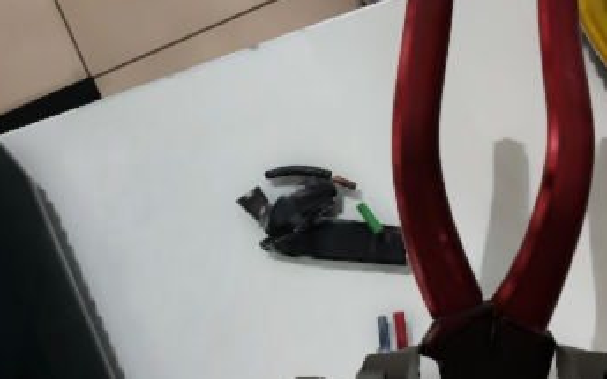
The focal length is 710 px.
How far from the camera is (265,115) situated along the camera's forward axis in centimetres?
30.2

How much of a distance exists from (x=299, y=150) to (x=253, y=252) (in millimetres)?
48

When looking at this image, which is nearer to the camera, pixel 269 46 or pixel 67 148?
pixel 269 46

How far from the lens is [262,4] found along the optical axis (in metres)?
1.19

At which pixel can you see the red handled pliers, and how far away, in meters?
(503, 372), 0.208 meters

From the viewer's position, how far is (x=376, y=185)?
0.29 meters

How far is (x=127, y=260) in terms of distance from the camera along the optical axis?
32.0 cm

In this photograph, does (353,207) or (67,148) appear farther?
(67,148)

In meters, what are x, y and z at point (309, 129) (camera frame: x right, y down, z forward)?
(0.004, -0.025, 0.298)

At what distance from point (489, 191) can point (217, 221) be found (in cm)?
11.5

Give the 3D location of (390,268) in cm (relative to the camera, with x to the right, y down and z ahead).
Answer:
(3.7, 3.3, 29.4)

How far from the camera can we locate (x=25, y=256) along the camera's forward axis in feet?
0.96

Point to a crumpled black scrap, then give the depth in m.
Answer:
(309, 196), 0.290 m

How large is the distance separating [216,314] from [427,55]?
158 millimetres

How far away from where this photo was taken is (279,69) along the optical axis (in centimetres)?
30.0

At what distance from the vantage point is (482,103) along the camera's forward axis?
281 millimetres

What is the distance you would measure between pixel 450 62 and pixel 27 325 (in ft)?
0.61

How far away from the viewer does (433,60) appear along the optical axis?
0.21 m
